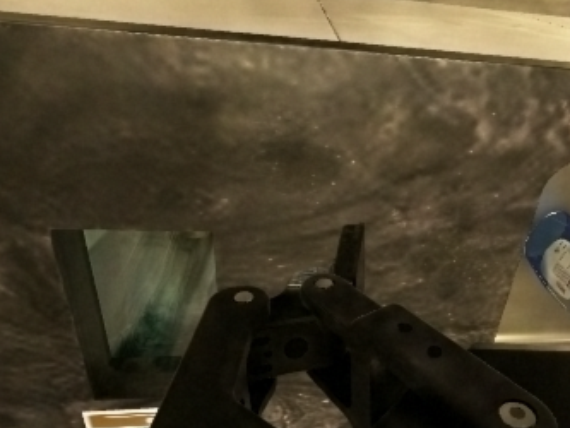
The depth of pixel <454, 47> exceeds that of pixel <528, 95> by 10.1 centimetres.
Seen from the camera, pixel <209, 136> lies at a depth of 42.5 centimetres.
Taking depth into account, pixel <528, 95> and pixel <428, 240> are 17.4 centimetres apart.
Given pixel <562, 175> and pixel <428, 240>, the farther one from the lens is pixel <562, 175>.
Looking through the camera, pixel <110, 168> is about 44.2 centimetres away.
From where the picture was taken, pixel <324, 214> is about 46.1 centimetres away.
